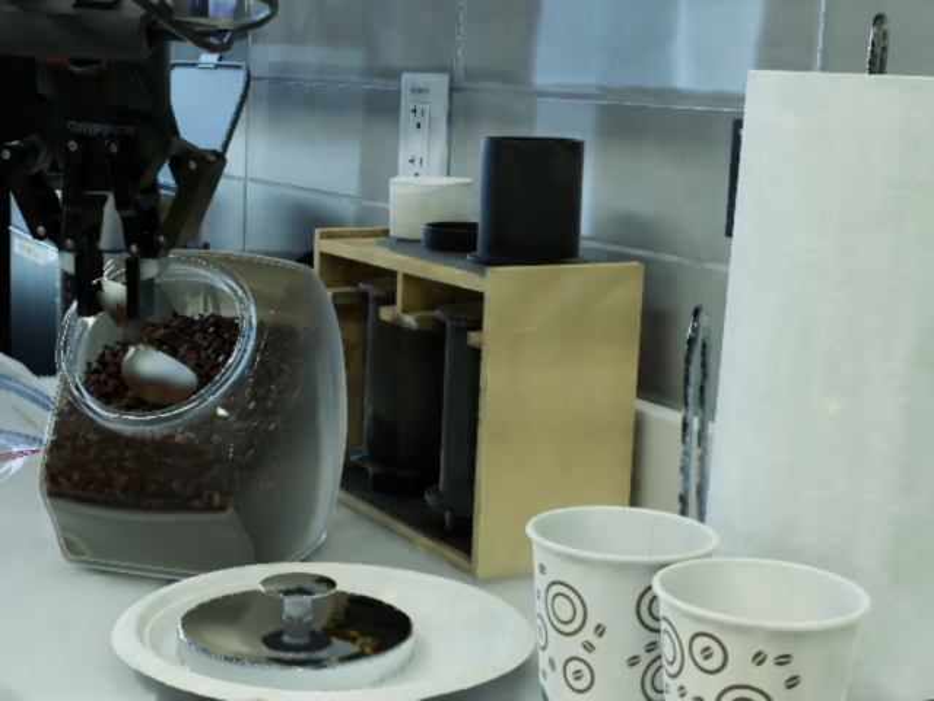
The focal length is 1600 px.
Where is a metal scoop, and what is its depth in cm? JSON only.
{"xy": [152, 376], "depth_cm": 97.1}
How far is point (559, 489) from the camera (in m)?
1.038
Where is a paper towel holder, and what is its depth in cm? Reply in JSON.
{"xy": [701, 320], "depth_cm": 77.9}
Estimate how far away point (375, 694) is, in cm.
76.7
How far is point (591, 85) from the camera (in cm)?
113.1
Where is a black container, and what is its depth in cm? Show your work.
Pixel: (526, 170)
Edge pixels: (478, 201), (582, 201)
Span in the image = 582 - 478 = 104 px
True span ~ 6.8 cm
Depth = focal length * true span / span in the image = 1600 * 6.8 / 104 = 104.6 cm
